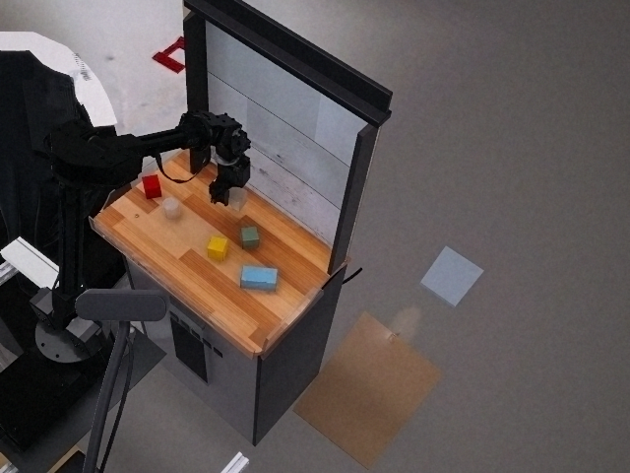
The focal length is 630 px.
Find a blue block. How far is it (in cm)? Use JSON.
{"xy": [260, 283], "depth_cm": 106.4}
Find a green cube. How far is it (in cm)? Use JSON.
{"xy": [246, 234], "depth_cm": 111.2}
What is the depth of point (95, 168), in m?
0.705
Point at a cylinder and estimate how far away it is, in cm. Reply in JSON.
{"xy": [168, 208], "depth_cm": 112.5}
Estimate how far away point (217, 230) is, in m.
1.146
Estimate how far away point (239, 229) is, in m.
1.152
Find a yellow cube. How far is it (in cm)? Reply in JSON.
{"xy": [220, 244], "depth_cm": 109.3}
